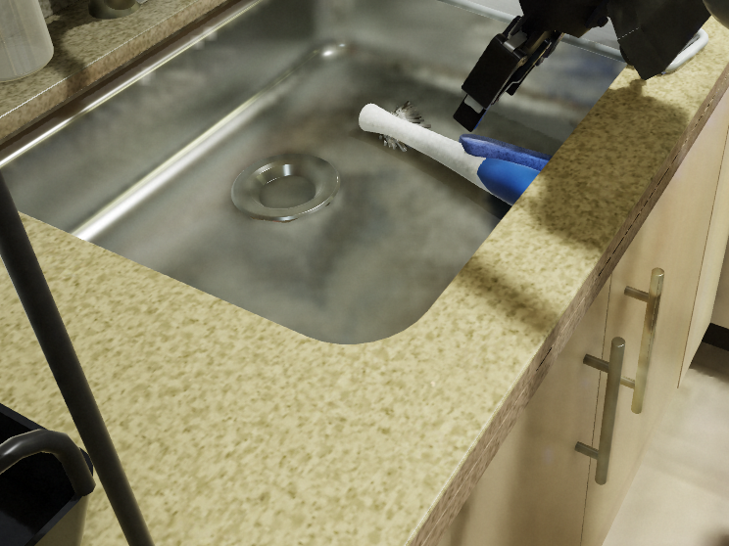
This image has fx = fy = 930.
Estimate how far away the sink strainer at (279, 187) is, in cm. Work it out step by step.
Real size ≈ 11.2 cm
Endpoints: (232, 187), (340, 187)
Size in pixels = 340 - 232 = 108 px
Distance from the camera = focal length · real size / size in pixels = 930 · 11.2 / 108 = 96.4 cm
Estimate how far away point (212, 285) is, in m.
0.85
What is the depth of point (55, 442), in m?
0.40
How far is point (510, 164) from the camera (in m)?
0.92
